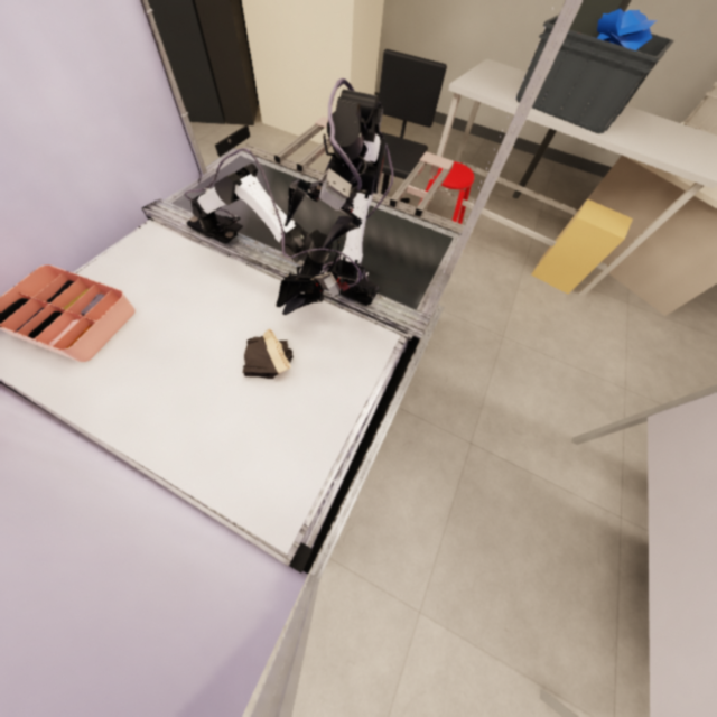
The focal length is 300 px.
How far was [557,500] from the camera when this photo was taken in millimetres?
1531

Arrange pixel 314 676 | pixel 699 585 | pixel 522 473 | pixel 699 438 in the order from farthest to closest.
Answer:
pixel 522 473
pixel 314 676
pixel 699 438
pixel 699 585

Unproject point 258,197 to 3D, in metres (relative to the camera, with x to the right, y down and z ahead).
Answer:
(-0.281, -0.451, 0.840)

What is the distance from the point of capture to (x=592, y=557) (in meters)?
1.417

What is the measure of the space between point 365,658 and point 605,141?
2.706 metres

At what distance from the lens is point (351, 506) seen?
2.982ft

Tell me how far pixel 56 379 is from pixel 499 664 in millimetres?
1879

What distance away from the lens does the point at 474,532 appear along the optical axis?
142.8 cm

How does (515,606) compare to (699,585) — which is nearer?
(699,585)

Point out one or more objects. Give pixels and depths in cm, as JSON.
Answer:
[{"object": "pink compartment box", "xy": [83, 350], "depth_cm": 85.5}]

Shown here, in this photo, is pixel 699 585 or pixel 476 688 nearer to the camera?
pixel 699 585

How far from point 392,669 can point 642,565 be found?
1.259m

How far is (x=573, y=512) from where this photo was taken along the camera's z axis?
1508 mm

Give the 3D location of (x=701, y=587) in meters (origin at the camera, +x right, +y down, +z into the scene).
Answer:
(0.976, 0.651, 0.851)

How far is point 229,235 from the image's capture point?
3.819ft

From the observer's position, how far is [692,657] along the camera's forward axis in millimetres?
803

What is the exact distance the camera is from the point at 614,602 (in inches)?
52.68

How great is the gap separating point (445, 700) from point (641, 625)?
0.926 m
